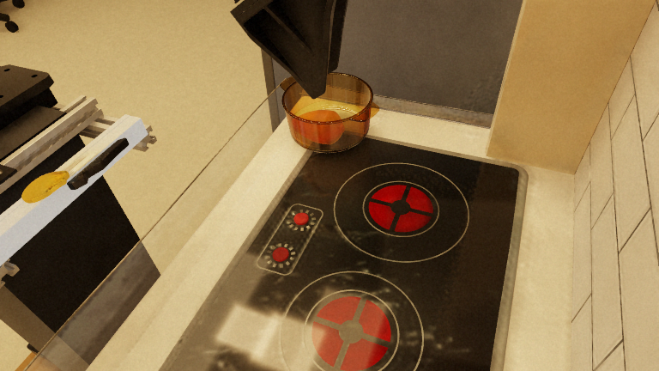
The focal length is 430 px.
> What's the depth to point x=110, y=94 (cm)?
180.7
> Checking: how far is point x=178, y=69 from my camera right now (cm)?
192.4
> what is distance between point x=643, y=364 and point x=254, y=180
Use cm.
29.9
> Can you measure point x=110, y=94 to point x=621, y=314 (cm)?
197.0
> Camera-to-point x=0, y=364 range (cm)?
99.2
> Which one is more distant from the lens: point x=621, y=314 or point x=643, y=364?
point x=621, y=314
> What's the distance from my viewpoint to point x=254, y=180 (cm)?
38.8
